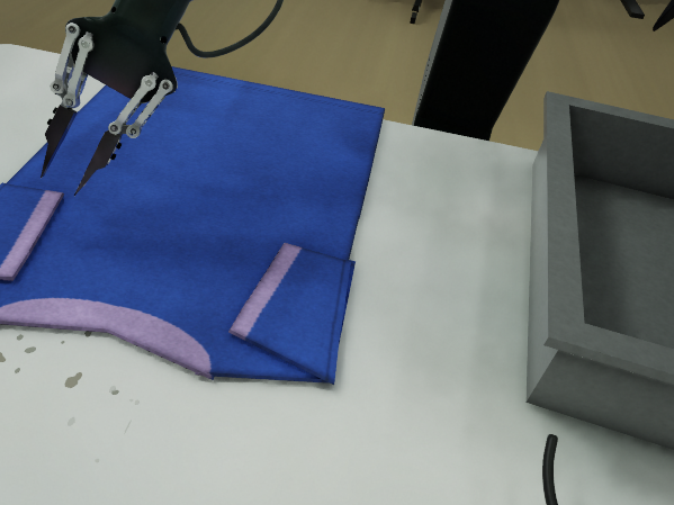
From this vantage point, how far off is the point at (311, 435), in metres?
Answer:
About 0.39 m.
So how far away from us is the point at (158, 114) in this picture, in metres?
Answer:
About 0.65 m.
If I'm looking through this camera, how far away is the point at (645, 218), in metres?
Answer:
Approximately 0.64 m.
